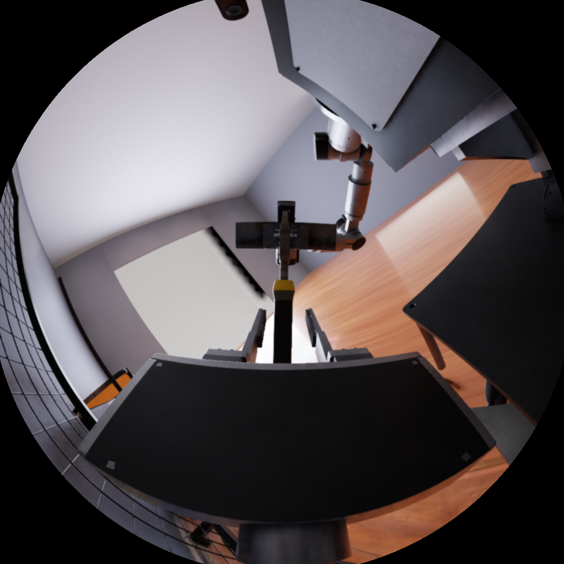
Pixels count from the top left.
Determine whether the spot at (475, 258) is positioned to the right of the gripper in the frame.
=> yep
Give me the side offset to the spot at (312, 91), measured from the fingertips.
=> right 3.7 cm
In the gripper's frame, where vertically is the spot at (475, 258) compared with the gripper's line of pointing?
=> up 6.6 cm
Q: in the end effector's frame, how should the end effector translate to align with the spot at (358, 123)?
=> right 8.7 cm / up 22.3 cm
